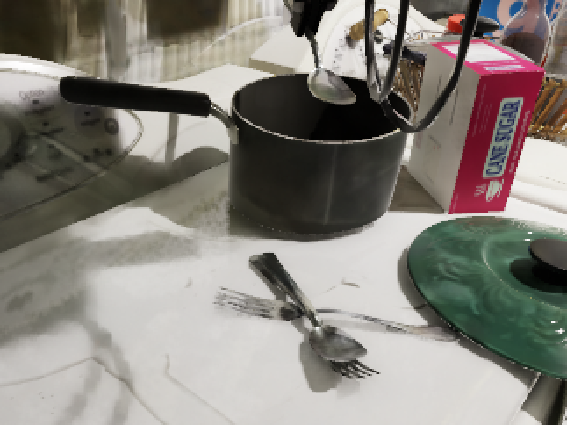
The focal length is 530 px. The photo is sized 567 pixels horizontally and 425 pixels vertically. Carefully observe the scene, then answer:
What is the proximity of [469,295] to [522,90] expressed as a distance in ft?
0.746

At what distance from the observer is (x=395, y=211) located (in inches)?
23.78

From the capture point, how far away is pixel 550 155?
73.1 cm

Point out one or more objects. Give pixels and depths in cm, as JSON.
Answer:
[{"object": "dark grey pot", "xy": [344, 183], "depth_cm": 51.5}, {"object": "spoon", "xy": [327, 343], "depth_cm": 39.0}]

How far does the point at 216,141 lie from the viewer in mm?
699

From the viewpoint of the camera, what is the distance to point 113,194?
575 mm

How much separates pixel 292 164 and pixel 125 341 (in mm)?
223

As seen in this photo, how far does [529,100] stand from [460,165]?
0.274 feet

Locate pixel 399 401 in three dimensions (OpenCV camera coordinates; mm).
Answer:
(76, 130, 352)

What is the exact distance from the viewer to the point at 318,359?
38.3cm

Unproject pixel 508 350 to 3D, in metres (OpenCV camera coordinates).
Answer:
(0.162, 0.105, 0.392)

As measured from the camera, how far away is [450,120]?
593mm

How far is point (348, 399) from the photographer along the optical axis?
0.349 metres

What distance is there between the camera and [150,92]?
503 millimetres
